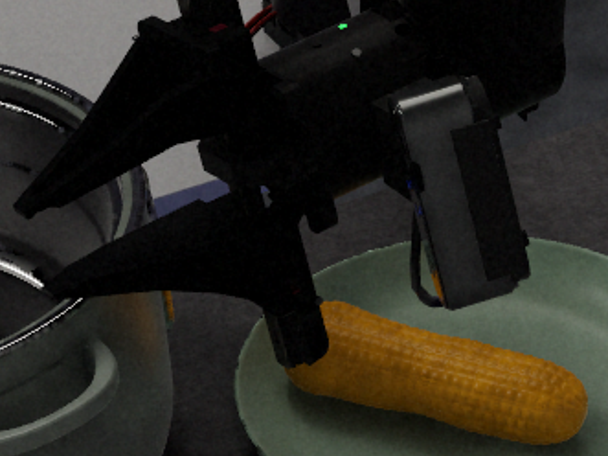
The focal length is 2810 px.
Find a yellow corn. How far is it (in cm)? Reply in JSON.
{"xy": [518, 403], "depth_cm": 113.2}
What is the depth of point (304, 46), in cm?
99.7
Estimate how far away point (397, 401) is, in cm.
116.0
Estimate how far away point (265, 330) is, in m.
1.199
